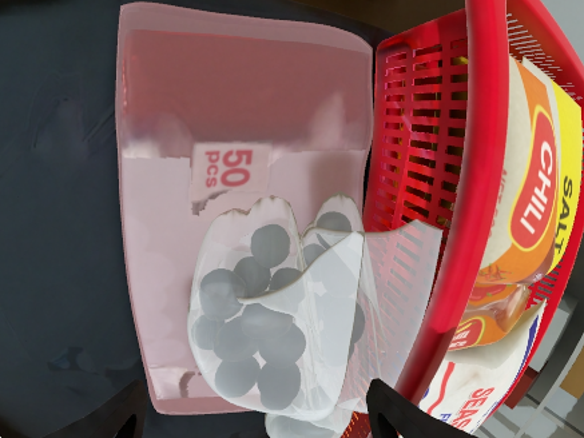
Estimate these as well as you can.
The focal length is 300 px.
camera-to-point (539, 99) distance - 104 millimetres
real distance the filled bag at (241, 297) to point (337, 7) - 296 millimetres
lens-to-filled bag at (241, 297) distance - 125 millimetres
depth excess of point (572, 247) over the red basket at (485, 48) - 168 millimetres
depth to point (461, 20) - 105 millimetres
